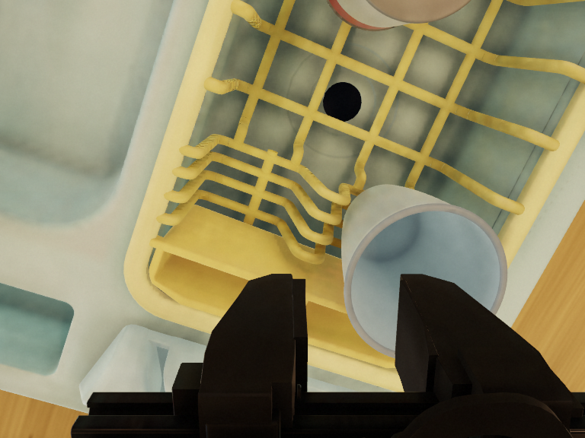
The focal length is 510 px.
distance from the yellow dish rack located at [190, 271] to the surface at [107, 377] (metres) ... 0.047
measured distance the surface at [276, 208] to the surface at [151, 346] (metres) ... 0.084
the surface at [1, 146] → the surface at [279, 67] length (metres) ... 0.124
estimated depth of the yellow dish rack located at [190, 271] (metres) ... 0.197
